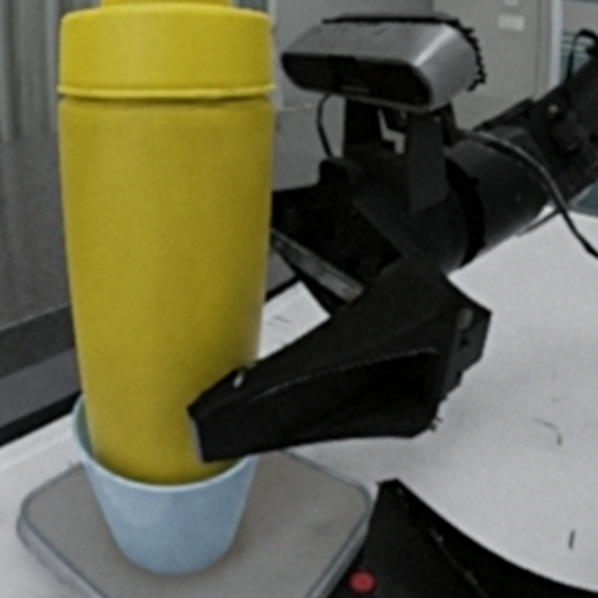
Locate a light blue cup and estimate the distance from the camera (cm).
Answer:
(135,520), 16.4 cm

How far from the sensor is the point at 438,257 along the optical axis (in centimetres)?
19.0

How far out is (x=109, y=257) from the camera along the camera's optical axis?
11.5 centimetres

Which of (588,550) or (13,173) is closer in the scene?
(588,550)

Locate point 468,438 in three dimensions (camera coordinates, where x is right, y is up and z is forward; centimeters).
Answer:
(13.0, -10.9, 34.6)

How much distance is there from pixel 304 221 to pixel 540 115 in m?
0.15

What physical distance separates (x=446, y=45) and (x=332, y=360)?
0.10 metres

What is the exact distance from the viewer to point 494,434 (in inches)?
13.76

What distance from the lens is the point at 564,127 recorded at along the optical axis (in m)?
0.22

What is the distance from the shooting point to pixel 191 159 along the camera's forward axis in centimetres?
10.5

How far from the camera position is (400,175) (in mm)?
175

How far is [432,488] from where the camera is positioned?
304 mm

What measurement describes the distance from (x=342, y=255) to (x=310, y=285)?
0.03m

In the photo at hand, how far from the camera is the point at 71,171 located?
10.9 centimetres

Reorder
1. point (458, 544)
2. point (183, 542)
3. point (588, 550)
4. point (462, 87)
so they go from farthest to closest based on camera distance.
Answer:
1. point (588, 550)
2. point (183, 542)
3. point (462, 87)
4. point (458, 544)

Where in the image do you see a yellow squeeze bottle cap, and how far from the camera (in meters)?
[179, 25], 0.090 meters

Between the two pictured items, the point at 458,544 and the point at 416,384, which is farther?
the point at 416,384

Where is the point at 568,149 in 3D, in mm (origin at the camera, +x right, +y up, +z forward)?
(146, 67, 222)

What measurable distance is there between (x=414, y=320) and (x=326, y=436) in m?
0.04
